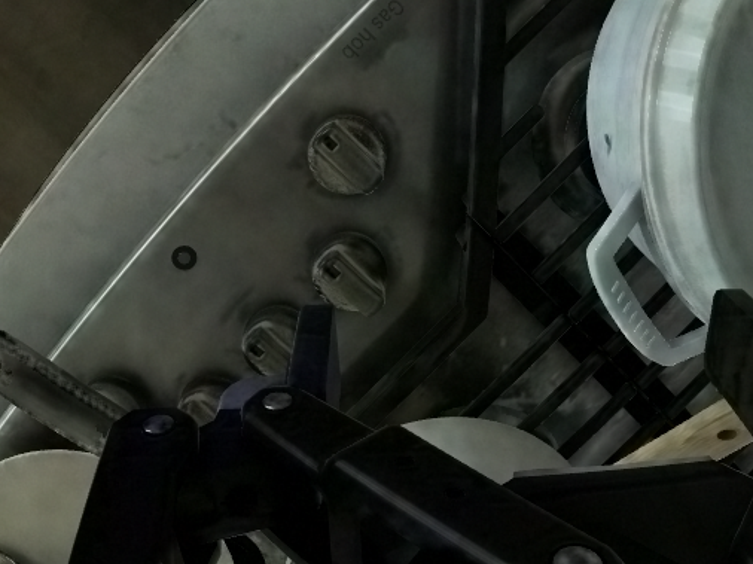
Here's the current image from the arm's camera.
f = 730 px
Checking: how far is the cream pot seen at <79, 414> from my camera right now? (in millimeters) Just the number. 281
Across, is the hob knob seen at <334, 273> bigger than 86 millimetres? Return a boolean. False
the hob knob seen at <334, 273> vs the light blue lidded pot seen at <621, 95>, which is further away hob knob
